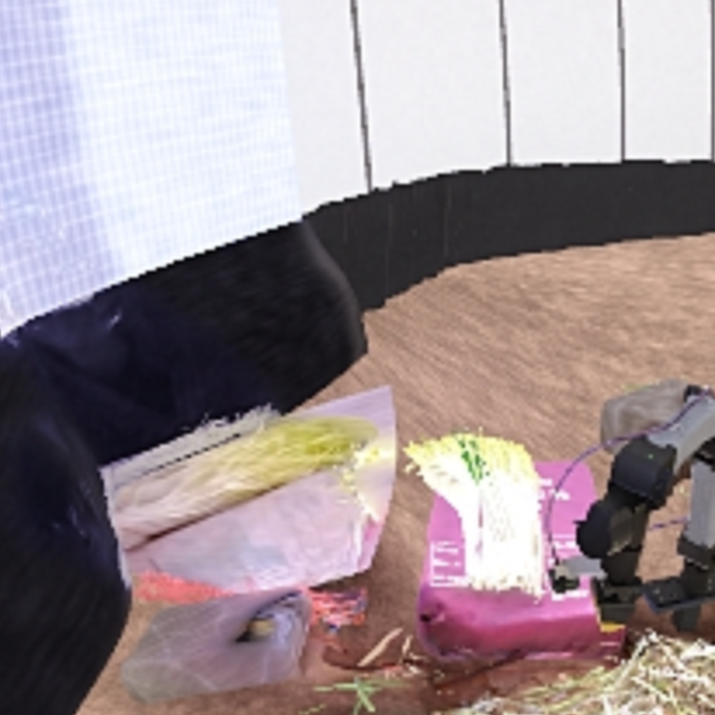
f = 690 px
Prompt: Is the plastic sheet located at (341, 494) more remote from the camera than the yellow-green white stalks located at (480, 550)? Return a boolean.
Response: True

Prompt: does the translucent plastic bag located at (220, 654) sit further than 0.8 m away from the lens
Return a boolean.
Response: True

Prompt: What distance is the point at (307, 411) from the camera at in m?
Response: Around 2.32 m

Prompt: Which lies at a shorter distance from the camera: the point at (251, 567) or the point at (244, 675)?
Response: The point at (244, 675)

Prompt: the depth at the point at (227, 626) in m?
Response: Around 1.24 m

Prompt: How far do you reckon the point at (258, 515) is from the plastic sheet located at (341, 494) in m?
Response: Around 0.23 m

Prompt: Checking: how far is the point at (626, 598) from my camera right now in m?
Response: Around 0.86 m

